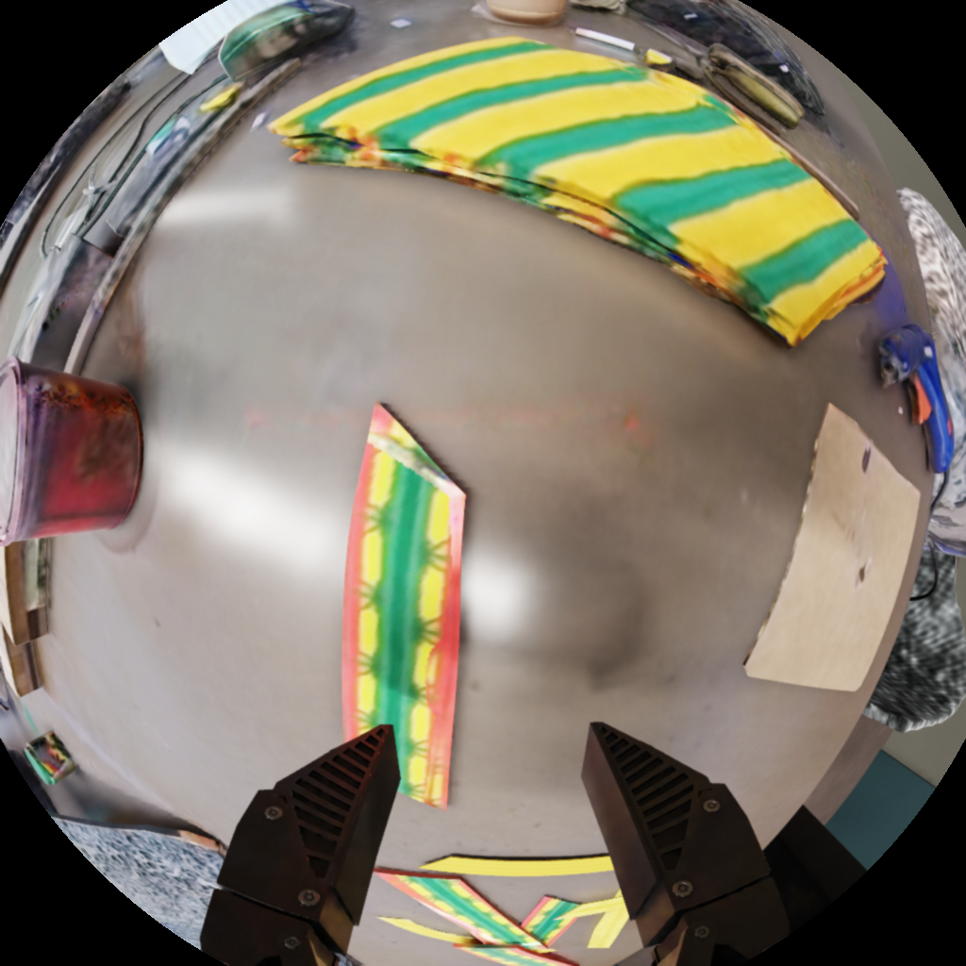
TCP lateral offset to pixel (863, 482):
Right 23.0 centimetres.
sideways move to pixel (636, 190):
Right 6.5 centimetres.
L/R offset from the gripper to the patterned strip at (405, 483):
Left 3.3 centimetres.
